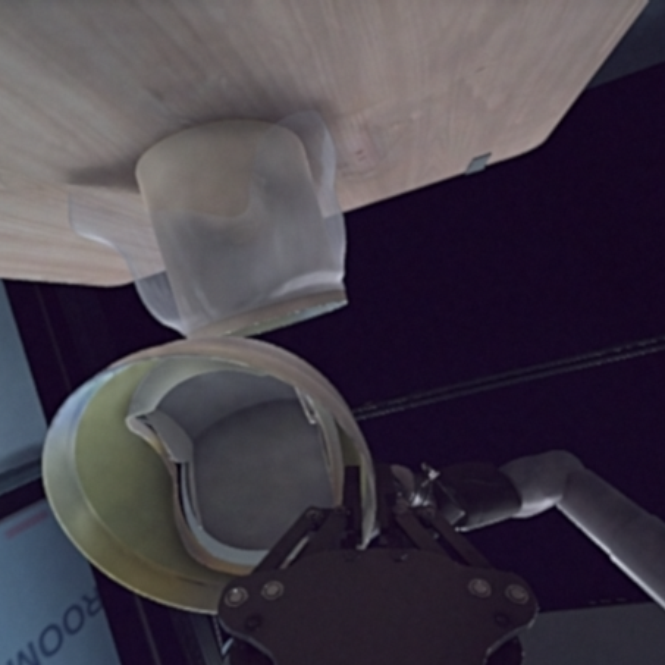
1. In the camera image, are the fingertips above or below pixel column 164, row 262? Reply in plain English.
The fingertips appear below pixel column 164, row 262 in the camera image.
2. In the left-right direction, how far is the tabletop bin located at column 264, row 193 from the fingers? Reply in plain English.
The TCP must translate sideways to align with the tabletop bin located at column 264, row 193, by 5.9 centimeters to the left.
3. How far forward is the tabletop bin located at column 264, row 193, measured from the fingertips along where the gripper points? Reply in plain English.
Along the gripper's pointing direction, the tabletop bin located at column 264, row 193 lies ahead of the fingertips by 11.6 centimeters.
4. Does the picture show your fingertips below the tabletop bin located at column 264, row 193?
Yes.
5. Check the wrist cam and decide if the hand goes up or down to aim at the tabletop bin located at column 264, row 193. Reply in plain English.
In the camera picture, the jaws need to travel toward the tabletop bin located at column 264, row 193 by going up.
